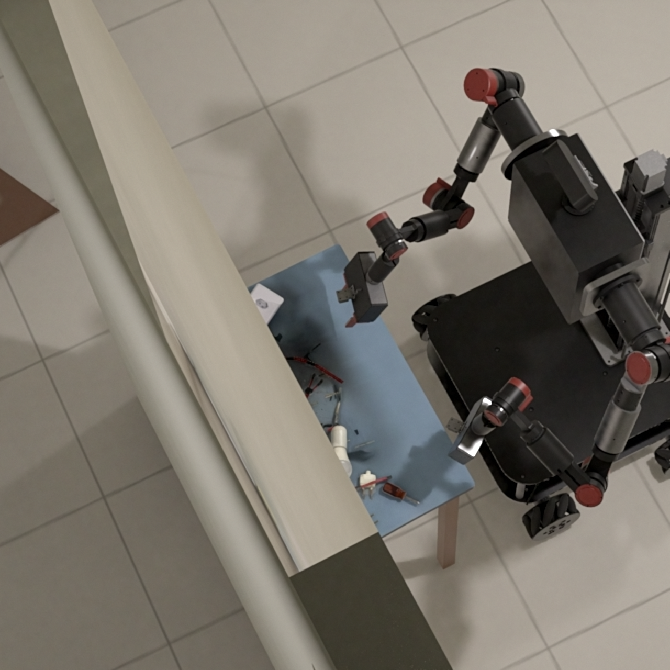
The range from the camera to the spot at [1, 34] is 2.96 meters.
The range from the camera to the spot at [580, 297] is 4.18 meters.
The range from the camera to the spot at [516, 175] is 4.15 meters.
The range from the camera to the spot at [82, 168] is 4.13 meters.
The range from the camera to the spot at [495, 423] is 4.09 meters.
